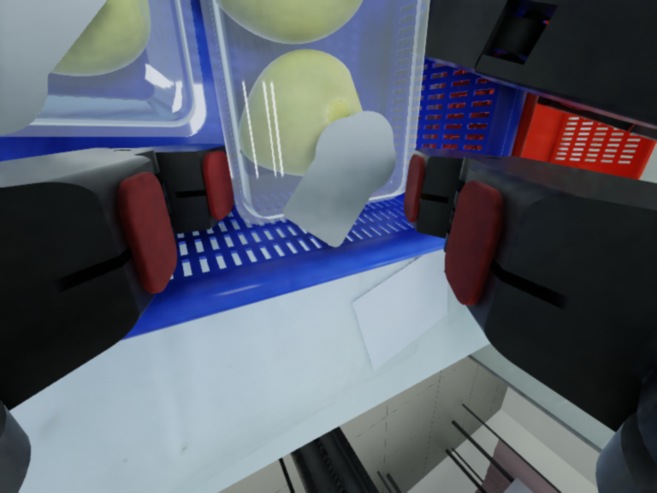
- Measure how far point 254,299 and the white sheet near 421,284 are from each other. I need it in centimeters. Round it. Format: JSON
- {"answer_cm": 31}
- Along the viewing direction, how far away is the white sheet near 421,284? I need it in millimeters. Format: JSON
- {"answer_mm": 380}
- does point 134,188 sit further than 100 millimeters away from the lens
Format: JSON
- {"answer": false}
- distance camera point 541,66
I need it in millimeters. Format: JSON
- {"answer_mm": 132}
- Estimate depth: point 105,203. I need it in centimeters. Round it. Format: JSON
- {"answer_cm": 6}
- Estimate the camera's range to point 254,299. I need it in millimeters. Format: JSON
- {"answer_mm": 125}
